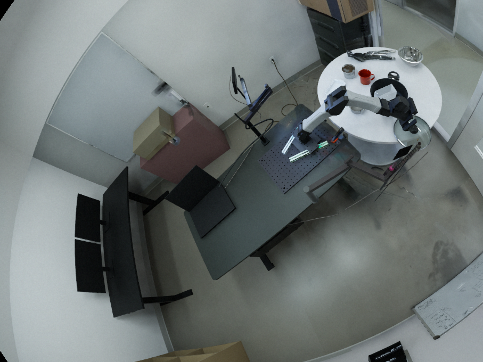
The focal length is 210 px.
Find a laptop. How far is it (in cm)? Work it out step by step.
Pixel: (205, 217)
Edge pixels: (182, 179), (221, 221)
Span in the image = √((221 - 182)² + (221 - 179)²) = 57 px
Actual span ≈ 38.3 cm
Depth = focal length · actual span / span in the image = 210 · 38.3 / 57 = 141.1 cm
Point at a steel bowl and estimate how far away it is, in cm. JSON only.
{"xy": [407, 57], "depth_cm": 109.5}
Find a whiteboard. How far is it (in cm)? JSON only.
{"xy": [445, 306], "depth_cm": 85.2}
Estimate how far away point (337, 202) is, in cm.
178.3
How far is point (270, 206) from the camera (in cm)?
124.2
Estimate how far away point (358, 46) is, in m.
1.525
